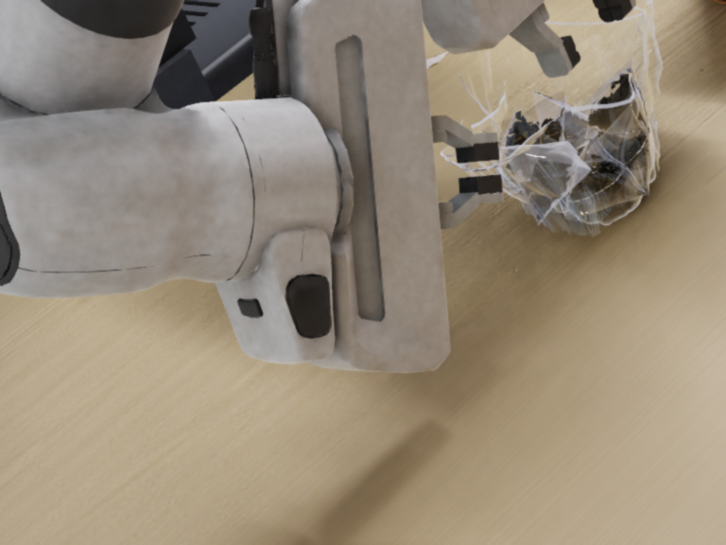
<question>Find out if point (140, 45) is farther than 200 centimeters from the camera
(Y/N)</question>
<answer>N</answer>
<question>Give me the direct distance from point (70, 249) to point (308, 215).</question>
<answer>Approximately 12.2 centimeters</answer>
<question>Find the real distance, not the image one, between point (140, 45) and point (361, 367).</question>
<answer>Approximately 19.4 centimeters</answer>
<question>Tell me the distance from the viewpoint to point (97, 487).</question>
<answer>Approximately 119.5 centimeters</answer>
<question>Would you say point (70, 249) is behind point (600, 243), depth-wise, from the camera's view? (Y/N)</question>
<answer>N</answer>
